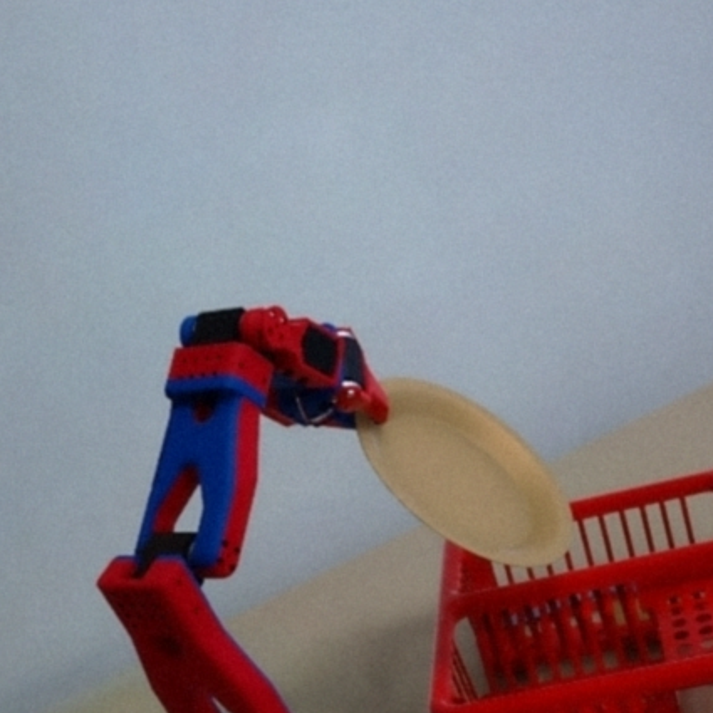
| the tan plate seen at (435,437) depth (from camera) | 113 centimetres. |
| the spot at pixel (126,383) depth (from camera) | 142 centimetres. |
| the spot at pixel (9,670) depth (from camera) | 142 centimetres. |
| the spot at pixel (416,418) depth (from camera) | 113 centimetres. |
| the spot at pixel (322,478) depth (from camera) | 152 centimetres. |
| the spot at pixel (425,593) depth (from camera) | 136 centimetres. |
